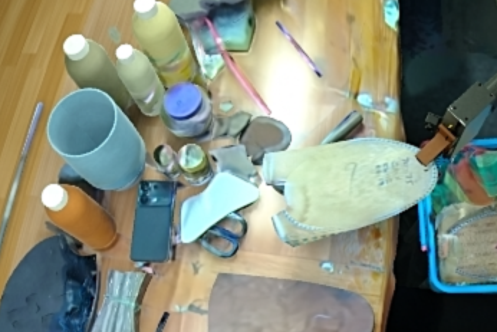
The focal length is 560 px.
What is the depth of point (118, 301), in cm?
96.0
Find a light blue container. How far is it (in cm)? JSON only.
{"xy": [88, 140], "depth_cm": 106.7}
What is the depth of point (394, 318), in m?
1.248
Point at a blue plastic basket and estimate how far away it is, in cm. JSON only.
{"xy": [470, 289], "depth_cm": 99.7}
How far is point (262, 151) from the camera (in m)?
1.039
